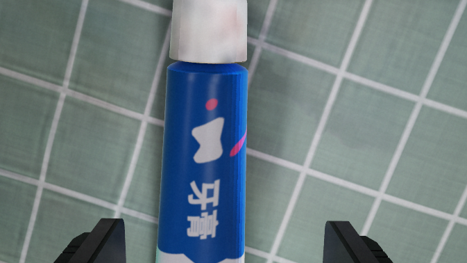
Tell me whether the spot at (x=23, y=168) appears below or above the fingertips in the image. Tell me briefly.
In the image, the spot at (x=23, y=168) is above the fingertips.
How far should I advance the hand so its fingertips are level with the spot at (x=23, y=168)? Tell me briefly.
Something like 6.2 cm.
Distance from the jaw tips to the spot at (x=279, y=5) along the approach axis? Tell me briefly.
Approximately 6.1 cm.
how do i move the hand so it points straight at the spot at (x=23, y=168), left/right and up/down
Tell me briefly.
9.6 cm left and 1.0 cm up, roughly.
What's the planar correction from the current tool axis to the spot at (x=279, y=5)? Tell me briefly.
Roughly 2.4 cm right and 8.3 cm up.
